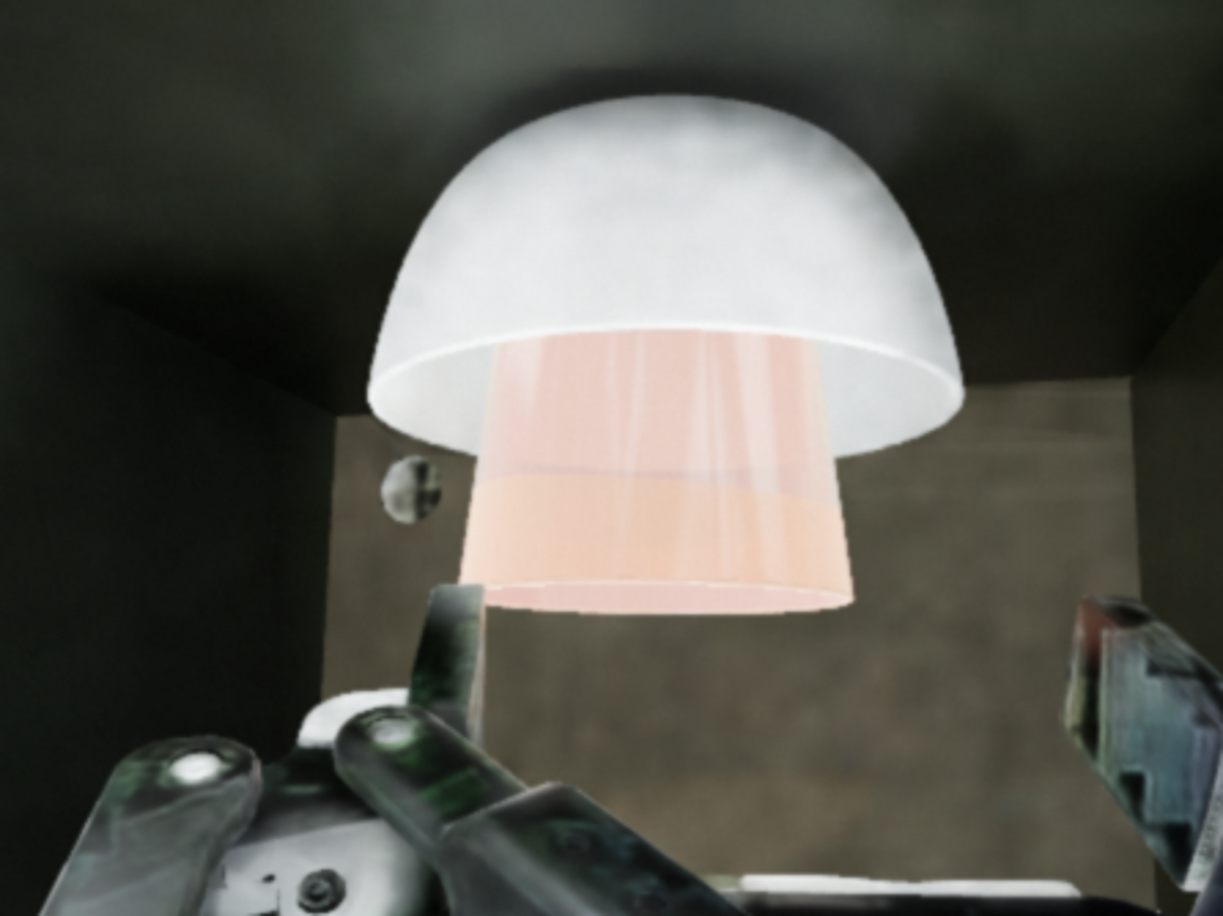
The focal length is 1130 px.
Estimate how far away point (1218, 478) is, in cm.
27.3
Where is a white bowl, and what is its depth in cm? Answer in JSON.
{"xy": [818, 261], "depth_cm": 17.8}
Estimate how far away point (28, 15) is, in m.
0.18
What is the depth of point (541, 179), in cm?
18.7
